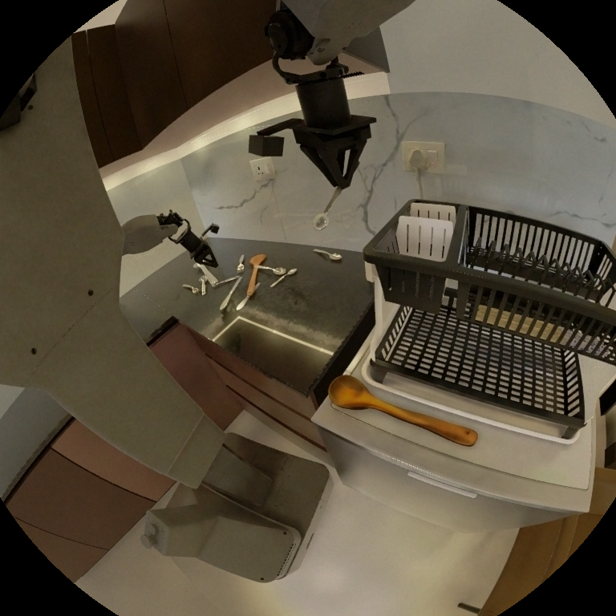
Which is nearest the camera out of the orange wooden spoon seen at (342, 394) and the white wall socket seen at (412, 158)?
the orange wooden spoon
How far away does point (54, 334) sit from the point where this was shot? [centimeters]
17.7 centimeters
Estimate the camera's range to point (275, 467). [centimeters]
82.2 centimeters
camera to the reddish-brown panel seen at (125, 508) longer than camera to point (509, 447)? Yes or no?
yes
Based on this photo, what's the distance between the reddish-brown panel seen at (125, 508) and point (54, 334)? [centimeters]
119.4 centimeters
